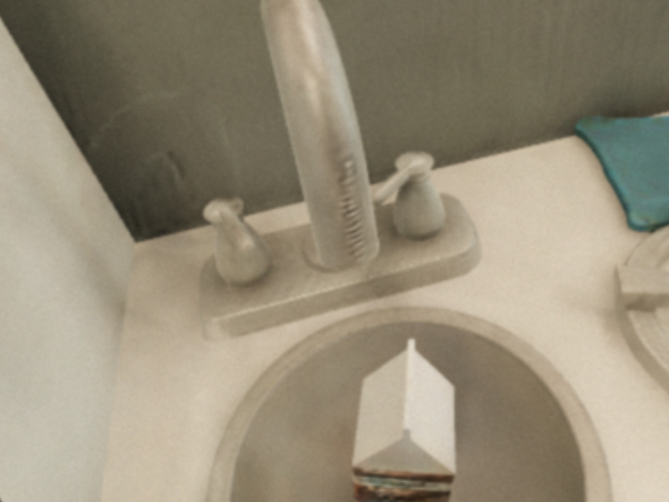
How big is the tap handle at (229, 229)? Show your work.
Real span ≈ 4.8 cm
Endpoints: (214, 200), (256, 283)
Span in pixels = √((256 − 214)² + (283 − 200)²) = 93 px
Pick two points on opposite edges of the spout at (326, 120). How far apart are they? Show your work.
Real span ≈ 1.9 cm
Endpoints: (288, 130), (355, 114)
Span in pixels = √((355 − 288)² + (130 − 114)²) = 69 px
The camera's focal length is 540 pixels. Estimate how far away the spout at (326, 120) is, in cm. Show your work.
Distance = focal length × real span ÷ span in pixels = 540 × 1.9 ÷ 69 = 14.9 cm
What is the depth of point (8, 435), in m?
0.174
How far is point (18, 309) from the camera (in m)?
0.197
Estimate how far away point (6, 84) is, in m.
0.228
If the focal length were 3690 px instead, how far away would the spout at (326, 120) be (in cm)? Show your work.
Distance = focal length × real span ÷ span in pixels = 3690 × 1.9 ÷ 69 = 101.6 cm
